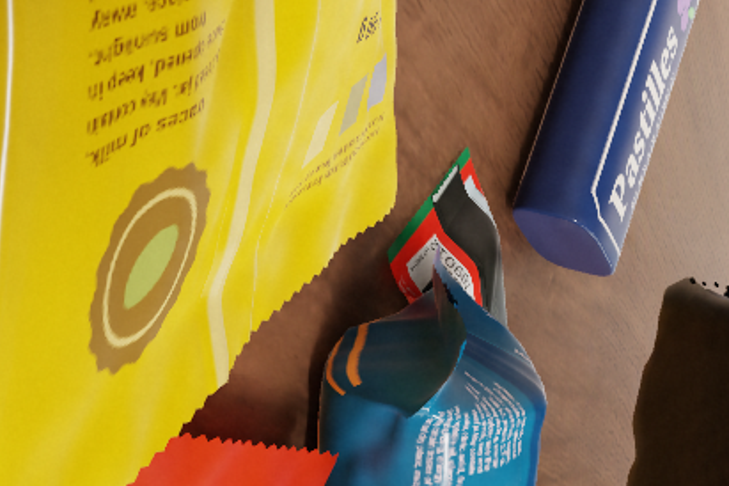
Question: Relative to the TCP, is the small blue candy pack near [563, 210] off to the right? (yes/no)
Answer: Yes

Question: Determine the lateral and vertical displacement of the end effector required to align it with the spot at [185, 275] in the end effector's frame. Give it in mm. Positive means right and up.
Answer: -5, -27

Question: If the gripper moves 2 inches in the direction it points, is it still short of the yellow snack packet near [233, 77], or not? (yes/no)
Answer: Yes

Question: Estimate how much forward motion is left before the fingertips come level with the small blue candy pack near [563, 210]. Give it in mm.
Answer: 199

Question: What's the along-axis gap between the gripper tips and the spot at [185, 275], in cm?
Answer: 6.9

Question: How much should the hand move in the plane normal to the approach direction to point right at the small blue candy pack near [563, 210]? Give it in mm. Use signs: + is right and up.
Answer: 75, -74

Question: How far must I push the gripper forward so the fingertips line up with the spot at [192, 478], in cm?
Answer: 8.5

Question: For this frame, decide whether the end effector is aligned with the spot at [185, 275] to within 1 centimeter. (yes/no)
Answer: No

